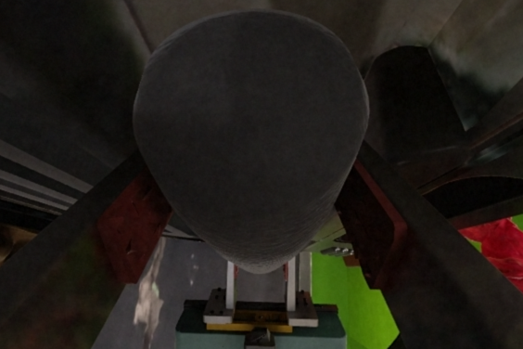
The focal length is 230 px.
I'd like to know the width of the black foam microphone at column 248, row 82.

About 3.8 centimetres.

Tell me the distance from the viewpoint to the black foam microphone at column 248, row 82.

It's about 3.2 centimetres away.

